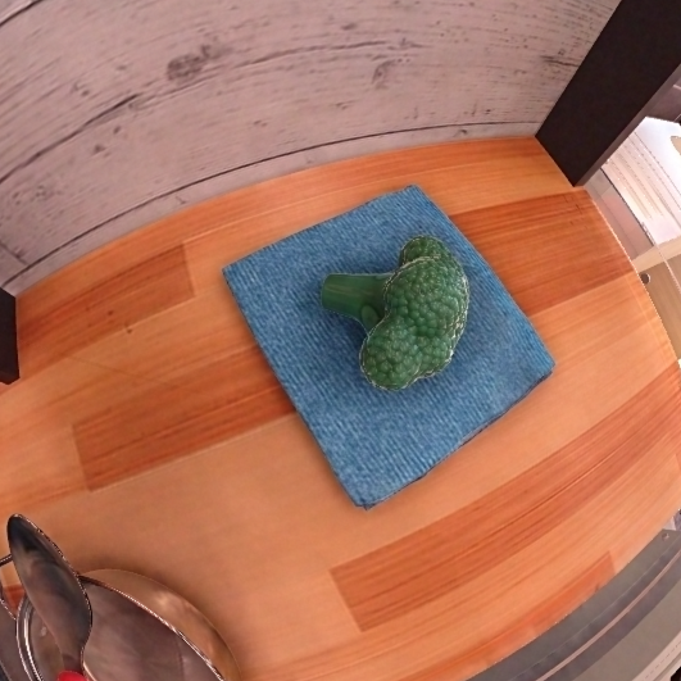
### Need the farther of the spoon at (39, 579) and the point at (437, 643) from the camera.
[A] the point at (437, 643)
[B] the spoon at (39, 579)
[A] the point at (437, 643)

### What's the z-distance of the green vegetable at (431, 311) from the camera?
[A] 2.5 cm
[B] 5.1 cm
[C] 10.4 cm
[C] 10.4 cm

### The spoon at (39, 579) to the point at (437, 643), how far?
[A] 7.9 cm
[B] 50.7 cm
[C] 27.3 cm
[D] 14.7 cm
[D] 14.7 cm

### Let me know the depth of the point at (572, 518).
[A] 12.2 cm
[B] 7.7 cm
[A] 12.2 cm

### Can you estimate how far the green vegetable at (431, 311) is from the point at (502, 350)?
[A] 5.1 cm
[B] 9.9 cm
[A] 5.1 cm

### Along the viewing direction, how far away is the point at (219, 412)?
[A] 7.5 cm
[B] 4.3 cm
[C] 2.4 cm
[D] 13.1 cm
[D] 13.1 cm

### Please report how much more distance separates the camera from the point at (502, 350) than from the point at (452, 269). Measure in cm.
2.5 cm

